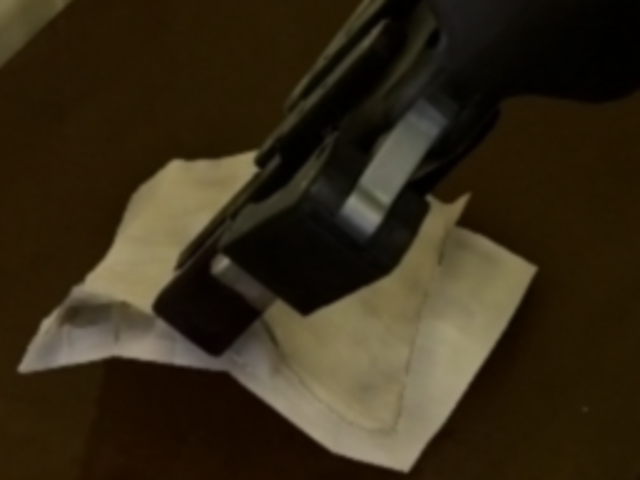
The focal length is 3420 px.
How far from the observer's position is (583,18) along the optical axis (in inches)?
29.16

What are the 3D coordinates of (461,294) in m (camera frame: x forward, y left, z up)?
(0.957, -0.040, -0.015)

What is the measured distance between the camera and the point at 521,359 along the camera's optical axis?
37.83 inches

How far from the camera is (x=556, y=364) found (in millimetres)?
958

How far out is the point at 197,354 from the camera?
85.2cm

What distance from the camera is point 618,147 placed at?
3.448ft

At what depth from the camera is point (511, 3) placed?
742 millimetres

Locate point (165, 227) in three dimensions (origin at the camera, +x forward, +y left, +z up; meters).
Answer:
(0.968, 0.044, 0.004)

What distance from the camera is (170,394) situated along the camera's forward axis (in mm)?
951

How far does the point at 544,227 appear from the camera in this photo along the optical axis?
101.6cm

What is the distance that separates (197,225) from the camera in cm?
95.5

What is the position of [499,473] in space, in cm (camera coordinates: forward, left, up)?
(91.8, -4.8, -6.3)
